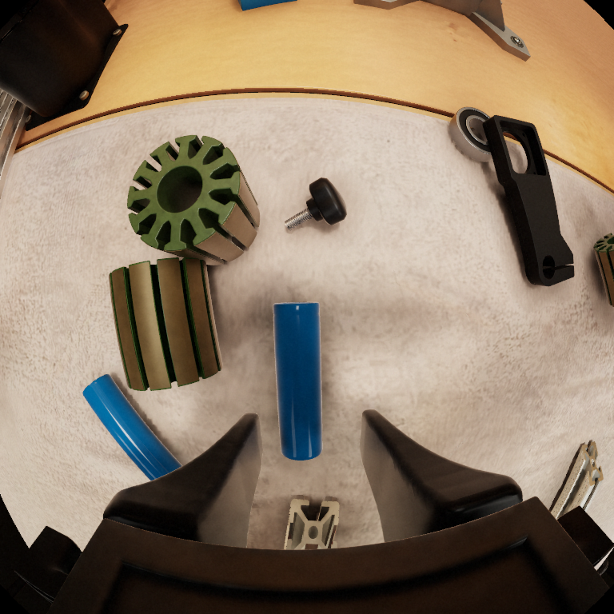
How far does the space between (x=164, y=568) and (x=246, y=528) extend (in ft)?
0.245

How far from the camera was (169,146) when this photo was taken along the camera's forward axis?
77 millimetres

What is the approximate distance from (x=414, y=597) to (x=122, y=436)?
0.442 feet

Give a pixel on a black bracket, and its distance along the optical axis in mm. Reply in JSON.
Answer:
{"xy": [532, 224], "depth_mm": 107}

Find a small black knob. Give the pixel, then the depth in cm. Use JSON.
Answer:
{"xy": [320, 209], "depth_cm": 10.4}

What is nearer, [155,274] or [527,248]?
[155,274]

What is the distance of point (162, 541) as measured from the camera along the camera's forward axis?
1.9 cm

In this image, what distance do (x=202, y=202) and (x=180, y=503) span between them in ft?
0.257

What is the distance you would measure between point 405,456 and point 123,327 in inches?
3.80

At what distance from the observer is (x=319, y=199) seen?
0.103m

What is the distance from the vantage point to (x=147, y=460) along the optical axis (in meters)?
0.105

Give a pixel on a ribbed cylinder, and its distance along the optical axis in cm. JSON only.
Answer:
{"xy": [172, 328], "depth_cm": 8.5}

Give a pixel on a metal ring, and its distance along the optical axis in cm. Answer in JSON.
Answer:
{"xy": [471, 146], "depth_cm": 11.2}

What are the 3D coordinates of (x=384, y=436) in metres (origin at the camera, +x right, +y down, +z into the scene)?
(0.025, 0.041, 0.083)

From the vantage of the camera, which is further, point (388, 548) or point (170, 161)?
point (170, 161)

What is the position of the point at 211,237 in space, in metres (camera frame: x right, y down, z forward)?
(-0.028, -0.020, 0.079)

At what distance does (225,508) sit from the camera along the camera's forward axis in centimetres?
5.6

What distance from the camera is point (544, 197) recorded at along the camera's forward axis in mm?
106

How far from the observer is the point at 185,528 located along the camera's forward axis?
0.036 meters

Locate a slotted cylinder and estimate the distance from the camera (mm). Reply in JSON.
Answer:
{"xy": [181, 203], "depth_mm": 97}

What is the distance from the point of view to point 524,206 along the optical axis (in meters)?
0.105

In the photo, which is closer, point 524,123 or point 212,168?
point 212,168
